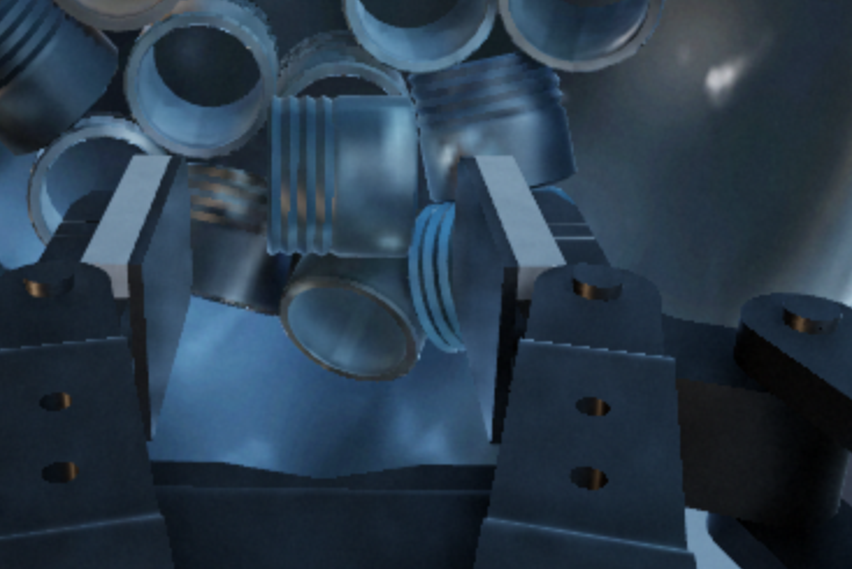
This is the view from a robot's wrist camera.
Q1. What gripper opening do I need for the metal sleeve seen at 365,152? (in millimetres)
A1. approximately 25 mm

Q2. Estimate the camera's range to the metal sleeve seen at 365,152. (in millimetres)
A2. approximately 191 mm

